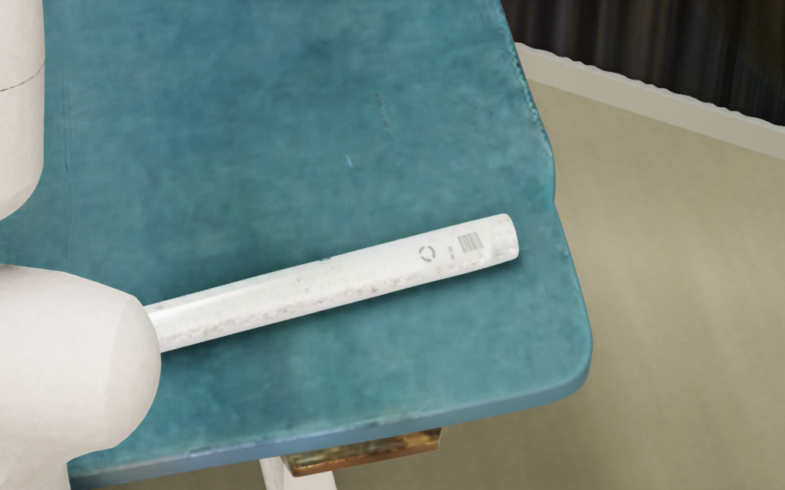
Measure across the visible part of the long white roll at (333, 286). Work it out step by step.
Physical size: about 3.8 cm
Edge pixels: (326, 258), (339, 306)
Apparent size = sqrt((339 - 326)^2 + (306 - 258)^2) = 50 px
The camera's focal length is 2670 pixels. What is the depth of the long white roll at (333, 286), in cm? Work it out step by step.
Distance from the camera = focal length * physical size / apparent size = 2670 * 3.8 / 50 = 202.9 cm
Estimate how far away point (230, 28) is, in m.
2.217
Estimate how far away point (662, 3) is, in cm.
263.7
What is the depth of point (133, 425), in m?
1.601
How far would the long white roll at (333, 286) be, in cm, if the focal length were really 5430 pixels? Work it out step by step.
Distance from the camera = focal length * physical size / apparent size = 5430 * 3.8 / 50 = 412.7 cm
